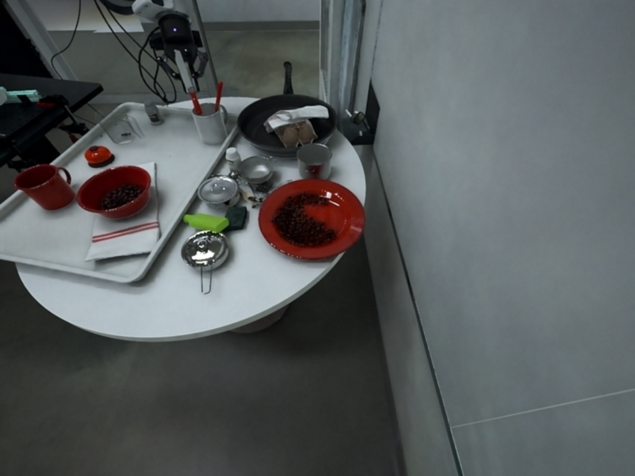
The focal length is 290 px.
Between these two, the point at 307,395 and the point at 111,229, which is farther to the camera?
the point at 307,395

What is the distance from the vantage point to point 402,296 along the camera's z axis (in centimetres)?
88.4

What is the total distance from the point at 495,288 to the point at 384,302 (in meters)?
0.694

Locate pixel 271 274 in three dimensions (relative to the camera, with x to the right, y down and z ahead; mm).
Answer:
(-99, 79, 621)

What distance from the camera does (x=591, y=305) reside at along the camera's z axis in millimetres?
283

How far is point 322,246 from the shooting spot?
658mm

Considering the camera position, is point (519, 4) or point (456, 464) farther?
point (456, 464)

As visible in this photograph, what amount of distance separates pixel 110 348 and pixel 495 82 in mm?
1566

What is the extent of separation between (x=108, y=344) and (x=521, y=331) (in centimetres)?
149.2

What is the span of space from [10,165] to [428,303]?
1221 mm

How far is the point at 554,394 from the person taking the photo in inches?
13.02

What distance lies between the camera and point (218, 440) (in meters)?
1.034

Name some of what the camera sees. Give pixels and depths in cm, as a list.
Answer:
- clear measuring cup (117, 130): 84.8 cm
- perforated metal bowl (262, 167): 81.8 cm
- metal container (319, 162): 83.9 cm
- red bowl (120, 176): 74.5 cm
- red handled knife (193, 96): 77.7 cm
- red plate (342, 199): 73.8 cm

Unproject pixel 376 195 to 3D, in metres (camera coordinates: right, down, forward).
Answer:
(0.241, -0.173, 1.168)

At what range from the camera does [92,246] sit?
64.3 cm

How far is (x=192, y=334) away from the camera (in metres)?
0.548

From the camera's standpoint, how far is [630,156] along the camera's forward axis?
24.5 centimetres

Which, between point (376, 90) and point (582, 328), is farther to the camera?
point (376, 90)
